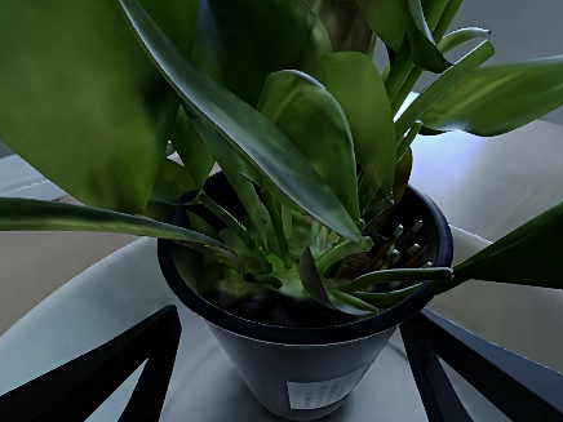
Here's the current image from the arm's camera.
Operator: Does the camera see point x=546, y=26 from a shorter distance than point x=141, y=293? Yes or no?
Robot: No.
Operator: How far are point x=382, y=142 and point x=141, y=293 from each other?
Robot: 16.8 centimeters.
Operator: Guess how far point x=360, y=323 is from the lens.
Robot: 6.2 centimeters.
